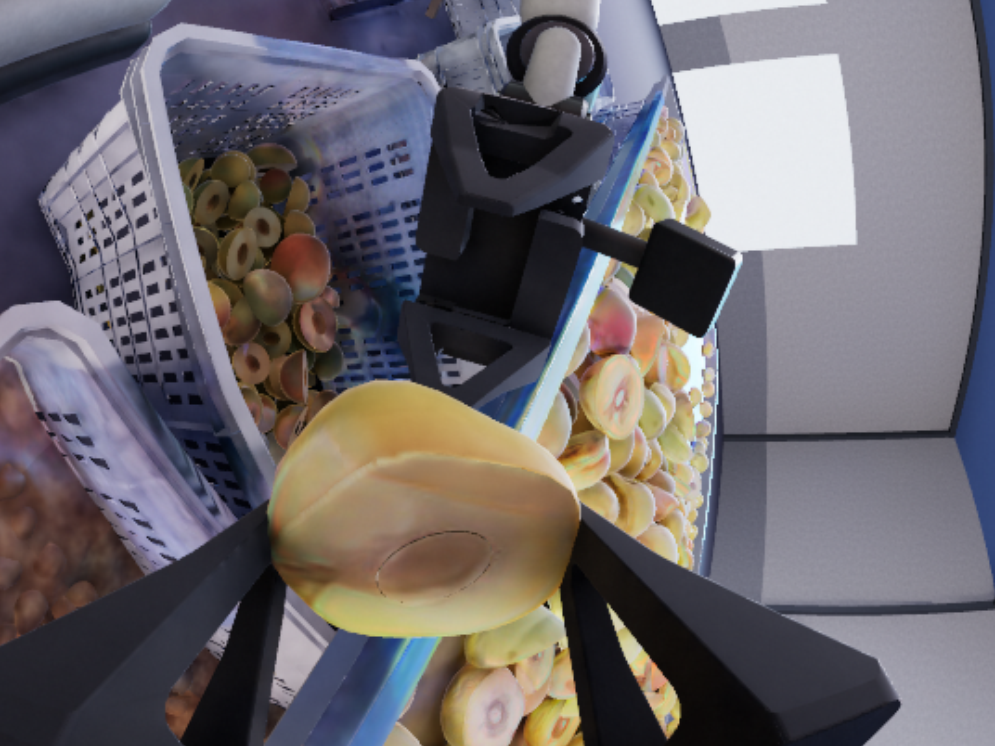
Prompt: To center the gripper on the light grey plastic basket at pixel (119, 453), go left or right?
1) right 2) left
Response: 2

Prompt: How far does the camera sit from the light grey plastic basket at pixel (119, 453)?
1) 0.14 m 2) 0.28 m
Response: 2

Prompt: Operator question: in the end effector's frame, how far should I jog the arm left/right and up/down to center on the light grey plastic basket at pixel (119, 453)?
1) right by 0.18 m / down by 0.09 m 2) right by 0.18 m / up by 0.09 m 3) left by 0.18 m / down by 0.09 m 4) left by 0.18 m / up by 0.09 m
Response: 3

